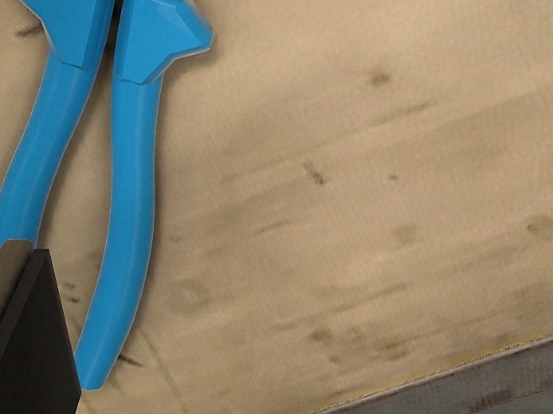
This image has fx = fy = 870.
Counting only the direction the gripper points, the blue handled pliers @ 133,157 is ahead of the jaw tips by 11.6 cm.
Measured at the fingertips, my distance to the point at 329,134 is 13.8 cm.
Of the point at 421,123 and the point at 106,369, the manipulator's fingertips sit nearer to the point at 421,123.
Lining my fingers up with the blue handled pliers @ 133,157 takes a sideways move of 6.0 cm to the left.
